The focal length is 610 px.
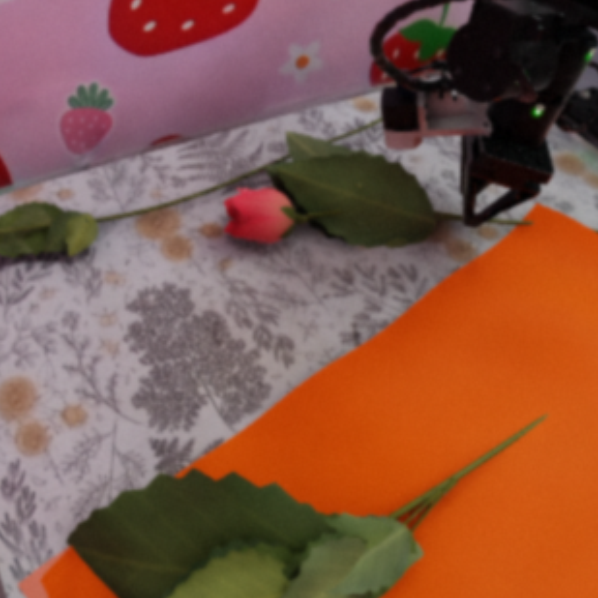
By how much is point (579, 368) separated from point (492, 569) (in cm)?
17.9

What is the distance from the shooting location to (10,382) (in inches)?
18.41

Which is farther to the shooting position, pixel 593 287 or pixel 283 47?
pixel 283 47

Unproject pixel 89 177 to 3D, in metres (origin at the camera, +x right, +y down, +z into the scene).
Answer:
(-0.229, -0.118, 0.630)

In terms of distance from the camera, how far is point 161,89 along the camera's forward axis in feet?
2.23

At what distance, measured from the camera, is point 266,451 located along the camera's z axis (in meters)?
0.43

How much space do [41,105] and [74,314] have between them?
0.27 m

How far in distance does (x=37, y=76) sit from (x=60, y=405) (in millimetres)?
359

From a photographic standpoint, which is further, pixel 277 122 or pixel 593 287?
pixel 277 122

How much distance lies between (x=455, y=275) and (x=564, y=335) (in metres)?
0.11

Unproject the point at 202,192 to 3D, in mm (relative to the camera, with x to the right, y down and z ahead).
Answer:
(-97, -101, 595)

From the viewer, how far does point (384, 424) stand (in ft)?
1.41

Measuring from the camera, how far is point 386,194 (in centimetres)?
56.4

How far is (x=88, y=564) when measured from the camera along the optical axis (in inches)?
14.71

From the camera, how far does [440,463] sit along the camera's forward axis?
15.86 inches

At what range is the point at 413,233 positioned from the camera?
562 mm
